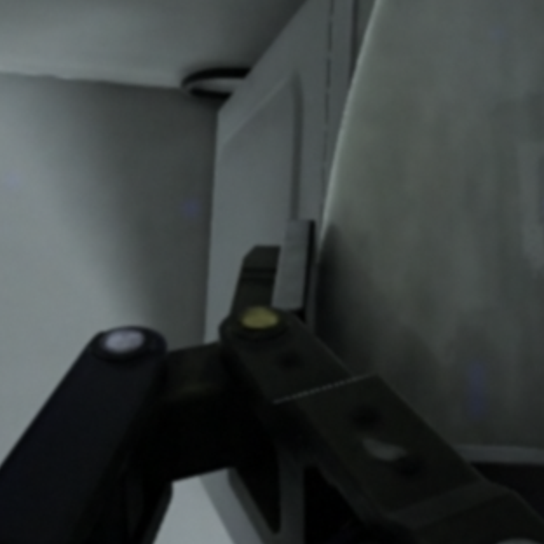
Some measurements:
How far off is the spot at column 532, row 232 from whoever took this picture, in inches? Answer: 5.1 inches
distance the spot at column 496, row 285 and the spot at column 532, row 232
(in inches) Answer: 0.4 inches
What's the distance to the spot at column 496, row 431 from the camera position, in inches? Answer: 5.0 inches
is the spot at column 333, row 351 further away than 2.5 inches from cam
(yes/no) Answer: yes
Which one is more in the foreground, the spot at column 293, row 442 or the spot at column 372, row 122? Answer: the spot at column 293, row 442
